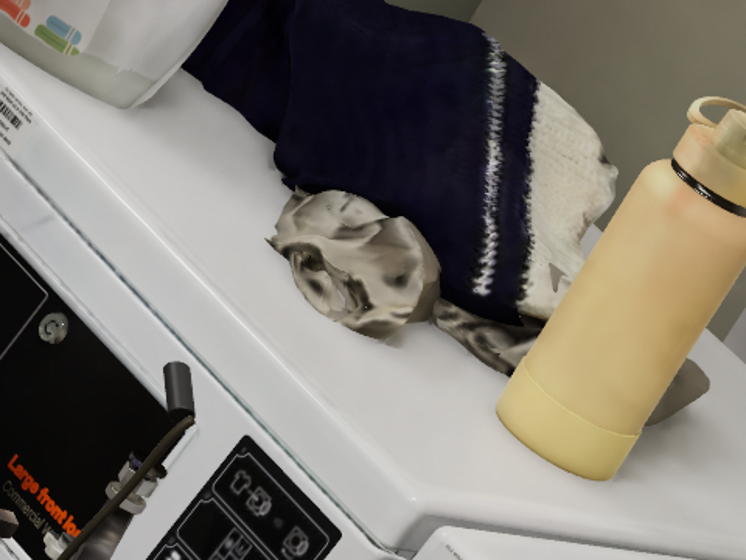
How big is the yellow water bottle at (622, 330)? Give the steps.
Real size ≈ 20.9 cm
Edges: (542, 457), (711, 191)
Apparent size = √((711 − 542)² + (457 − 191)²) = 315 px
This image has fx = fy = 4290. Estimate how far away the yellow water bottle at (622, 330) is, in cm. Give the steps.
Distance = focal length × real size / apparent size = 4290 × 20.9 / 315 = 284.6 cm
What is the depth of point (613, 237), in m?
2.813
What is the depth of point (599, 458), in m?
2.835
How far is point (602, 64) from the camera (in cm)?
359.1
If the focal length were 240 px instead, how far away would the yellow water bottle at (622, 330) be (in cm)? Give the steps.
Distance = focal length × real size / apparent size = 240 × 20.9 / 315 = 15.9 cm
